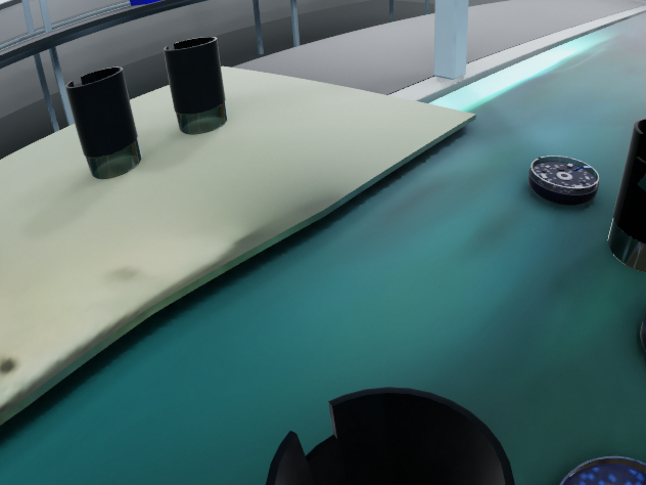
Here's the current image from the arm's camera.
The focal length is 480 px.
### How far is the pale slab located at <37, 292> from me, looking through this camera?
0.321 m

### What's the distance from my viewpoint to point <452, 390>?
0.245 m

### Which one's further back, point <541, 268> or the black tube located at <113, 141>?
the black tube located at <113, 141>

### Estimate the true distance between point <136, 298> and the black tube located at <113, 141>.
0.213 m

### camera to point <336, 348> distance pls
0.281 m

